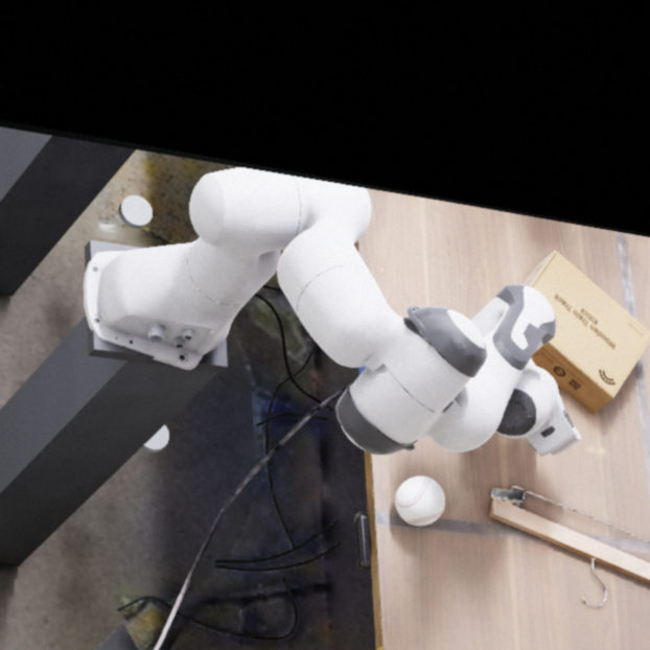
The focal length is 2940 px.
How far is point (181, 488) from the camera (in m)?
5.116
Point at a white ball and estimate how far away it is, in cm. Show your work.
Position in the image: (419, 500)
Edge pixels: (395, 501), (444, 501)
Size in the image = 444 − 395 = 49 px
Actual size ≈ 7.2 cm
Depth = focal length × actual size / size in the image = 2940 × 7.2 / 49 = 432.0 cm
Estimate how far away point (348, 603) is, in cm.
519.0
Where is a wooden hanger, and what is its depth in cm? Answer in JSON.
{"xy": [507, 509], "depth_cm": 434.4}
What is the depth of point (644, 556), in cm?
445.4
